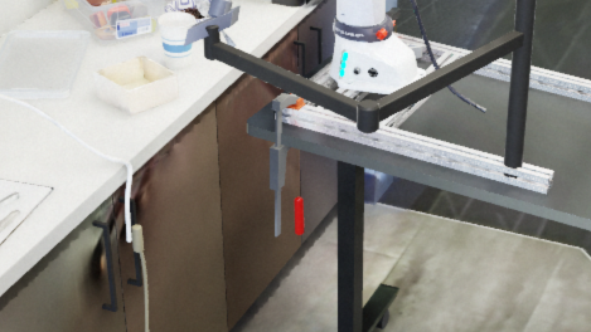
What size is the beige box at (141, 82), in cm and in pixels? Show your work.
Physical size ≈ 17.1 cm
Edges: (101, 97), (173, 72)
Apparent size = √((173 - 101)² + (97 - 72)²) = 76 px
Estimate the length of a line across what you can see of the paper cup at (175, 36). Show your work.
Physical size ≈ 13.8 cm
Edges: (175, 11), (175, 70)
Apparent size = 70 - 11 = 59 px
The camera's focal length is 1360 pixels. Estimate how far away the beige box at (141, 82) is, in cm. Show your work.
Depth = focal length · physical size / apparent size = 1360 · 17.1 / 76 = 306.0 cm
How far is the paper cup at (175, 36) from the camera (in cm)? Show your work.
Depth = focal length · physical size / apparent size = 1360 · 13.8 / 59 = 318.1 cm
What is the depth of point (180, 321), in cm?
329.5
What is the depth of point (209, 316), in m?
3.450
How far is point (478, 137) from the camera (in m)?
3.020
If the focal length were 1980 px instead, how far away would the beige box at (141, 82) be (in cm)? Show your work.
Depth = focal length · physical size / apparent size = 1980 · 17.1 / 76 = 445.5 cm
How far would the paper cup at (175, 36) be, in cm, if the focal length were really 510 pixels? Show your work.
Depth = focal length · physical size / apparent size = 510 · 13.8 / 59 = 119.3 cm
